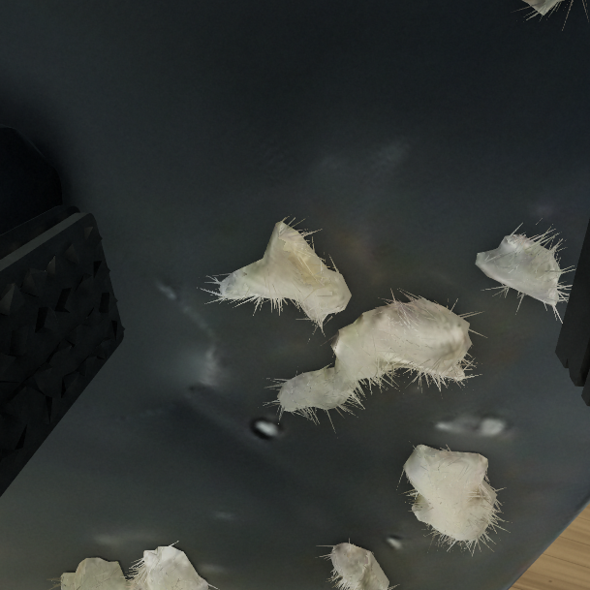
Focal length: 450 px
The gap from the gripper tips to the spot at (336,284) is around five centimetres.
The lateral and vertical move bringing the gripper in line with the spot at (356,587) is zero centimetres to the right and fifteen centimetres down.
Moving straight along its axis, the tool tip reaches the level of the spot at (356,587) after four centimetres.
